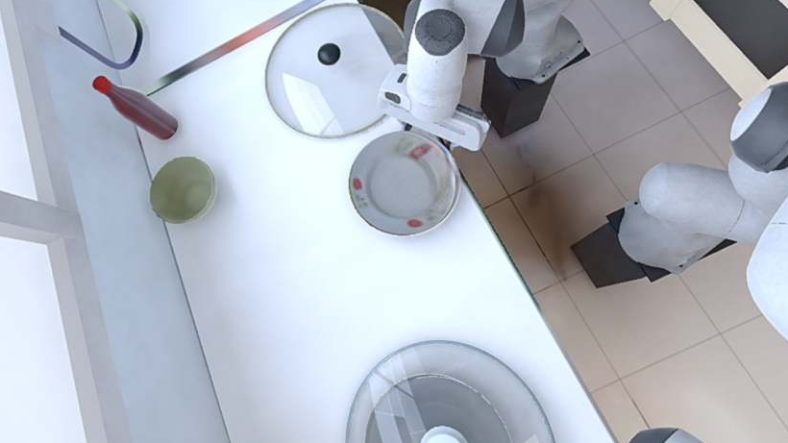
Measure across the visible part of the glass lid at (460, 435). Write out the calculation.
Actual span ≈ 31.8 cm
Edge pixels: (346, 435), (553, 435)
Span in pixels = 553 − 346 = 207 px
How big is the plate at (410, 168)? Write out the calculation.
Actual span ≈ 20.3 cm
Edge pixels: (348, 183), (460, 183)
Span in pixels = 460 − 348 = 112 px
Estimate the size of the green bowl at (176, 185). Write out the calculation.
Actual span ≈ 14.1 cm
Edge pixels: (183, 155), (183, 223)
Span in pixels = 223 − 155 = 68 px
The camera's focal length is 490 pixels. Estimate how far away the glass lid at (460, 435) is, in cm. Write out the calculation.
Depth = focal length × actual span / span in pixels = 490 × 31.8 / 207 = 75.3 cm
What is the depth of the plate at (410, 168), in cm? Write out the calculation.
Depth = focal length × actual span / span in pixels = 490 × 20.3 / 112 = 88.8 cm
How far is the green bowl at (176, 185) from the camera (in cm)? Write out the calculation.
Depth = focal length × actual span / span in pixels = 490 × 14.1 / 68 = 101.6 cm
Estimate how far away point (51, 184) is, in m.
0.670
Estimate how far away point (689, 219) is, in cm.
80.2
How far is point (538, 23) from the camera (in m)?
1.102
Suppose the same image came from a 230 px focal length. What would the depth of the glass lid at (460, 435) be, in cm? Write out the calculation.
Depth = focal length × actual span / span in pixels = 230 × 31.8 / 207 = 35.3 cm
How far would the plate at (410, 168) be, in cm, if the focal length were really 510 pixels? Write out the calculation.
Depth = focal length × actual span / span in pixels = 510 × 20.3 / 112 = 92.4 cm
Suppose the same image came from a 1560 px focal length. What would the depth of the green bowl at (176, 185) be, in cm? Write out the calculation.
Depth = focal length × actual span / span in pixels = 1560 × 14.1 / 68 = 323.5 cm
